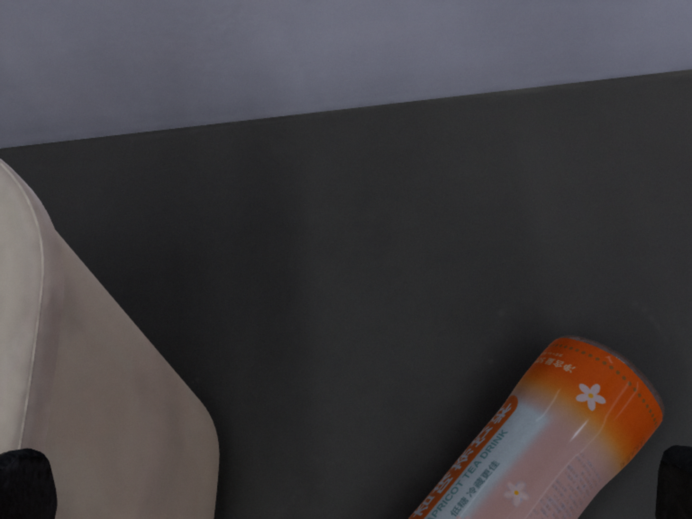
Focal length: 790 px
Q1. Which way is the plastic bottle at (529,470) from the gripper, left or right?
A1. To reach the plastic bottle at (529,470), the hand has to go right.

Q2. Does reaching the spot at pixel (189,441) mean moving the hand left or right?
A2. With the gripper as reference, the spot at pixel (189,441) sits to the left.

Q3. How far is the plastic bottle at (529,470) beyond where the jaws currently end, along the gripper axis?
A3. Looking down the gripper's axis, the fingertips are behind the plastic bottle at (529,470) by 139 mm.

